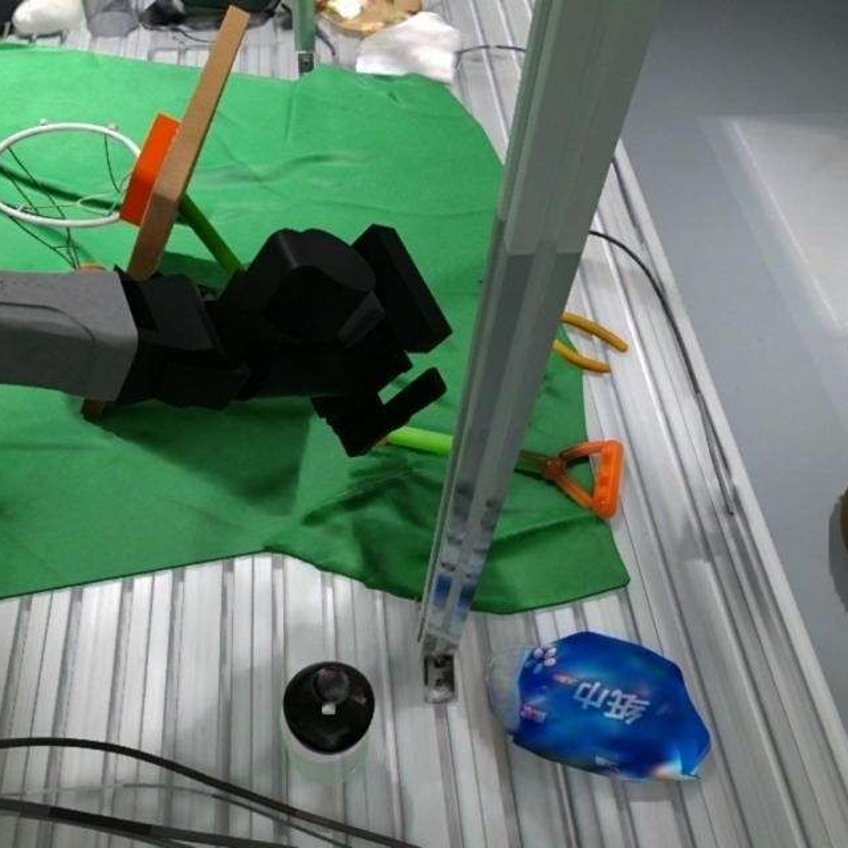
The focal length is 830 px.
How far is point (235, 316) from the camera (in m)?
0.530
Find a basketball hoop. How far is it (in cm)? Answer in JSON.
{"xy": [166, 145], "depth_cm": 69.3}
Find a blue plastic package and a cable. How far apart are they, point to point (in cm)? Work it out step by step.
Blue plastic package: at (627, 725), depth ≈ 64.9 cm
Cable: at (264, 800), depth ≈ 64.3 cm
Offset across the image ≈ 28.7 cm
Depth offset = 64.9 - 64.3 = 0.6 cm
Straight-line distance = √(offset across the image² + depth offset²) = √(28.7² + 0.6²) = 28.7 cm
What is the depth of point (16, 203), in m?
1.014
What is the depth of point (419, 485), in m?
0.795
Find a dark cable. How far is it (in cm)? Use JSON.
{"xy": [137, 826], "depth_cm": 60.6}
